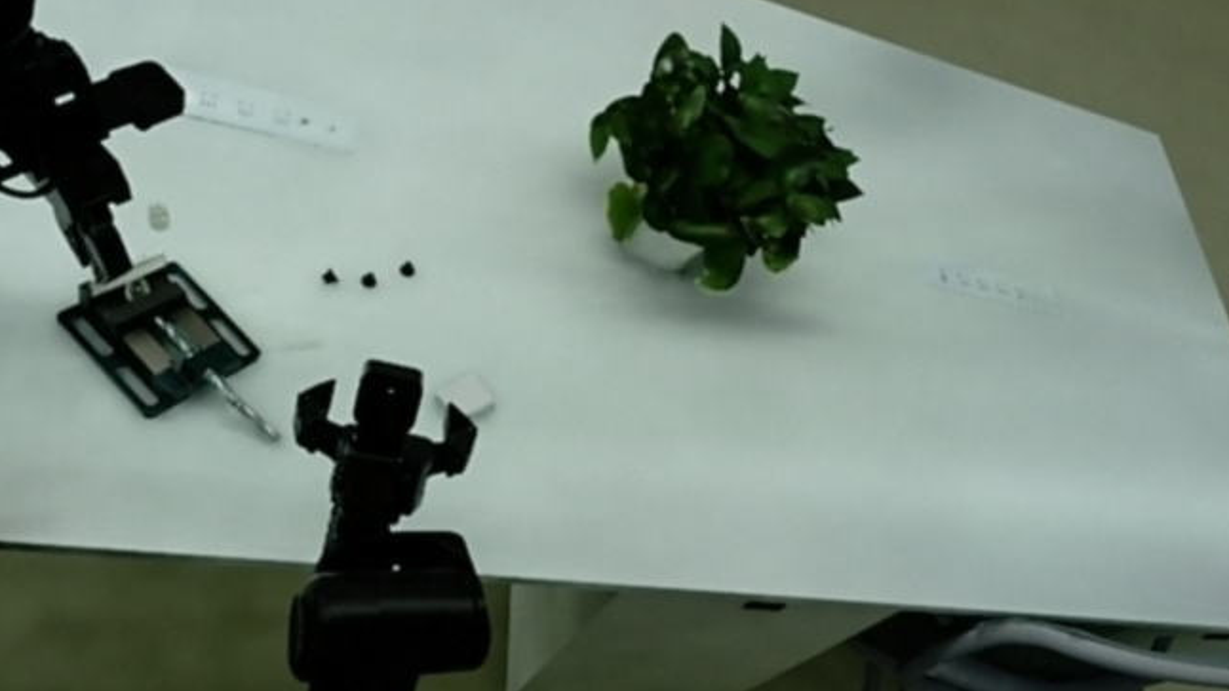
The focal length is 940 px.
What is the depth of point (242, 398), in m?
1.043
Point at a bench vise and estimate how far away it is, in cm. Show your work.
Position in the image: (156, 377)
Edges: (131, 405), (228, 316)
Span in the image = √((228 − 131)² + (405 − 316)²) = 132 px
Actual span ≈ 14.3 cm
Distance from the camera = focal length × actual span ÷ span in the image = 940 × 14.3 ÷ 132 = 101.8 cm
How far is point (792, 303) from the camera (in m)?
1.456
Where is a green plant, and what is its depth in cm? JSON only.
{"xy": [710, 168], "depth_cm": 117.6}
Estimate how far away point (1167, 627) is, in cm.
149.7
